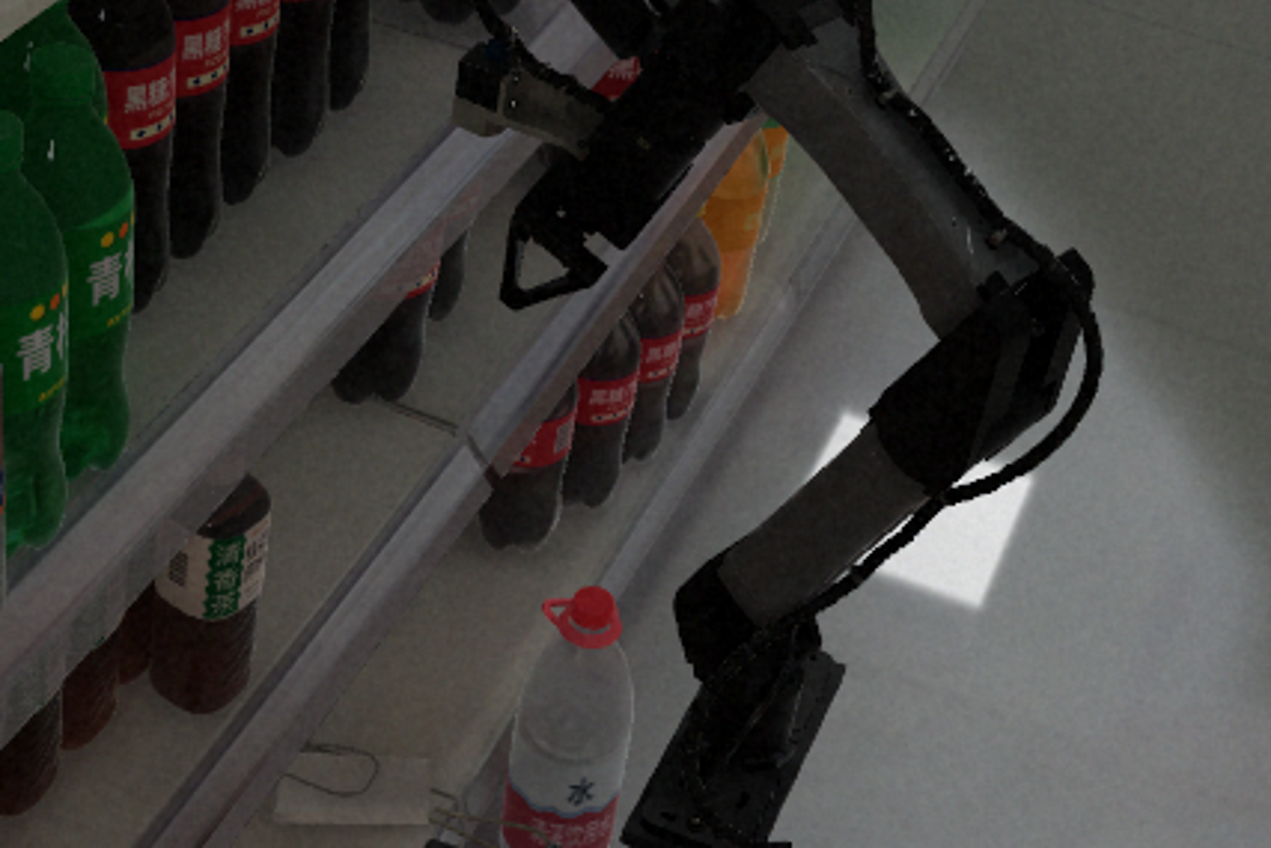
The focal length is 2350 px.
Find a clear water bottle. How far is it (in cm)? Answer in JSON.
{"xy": [584, 679], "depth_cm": 196.0}
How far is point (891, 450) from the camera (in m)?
1.30
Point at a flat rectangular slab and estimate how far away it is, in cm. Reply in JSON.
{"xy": [397, 778], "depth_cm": 197.4}
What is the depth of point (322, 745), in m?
1.99
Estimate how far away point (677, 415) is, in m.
2.44
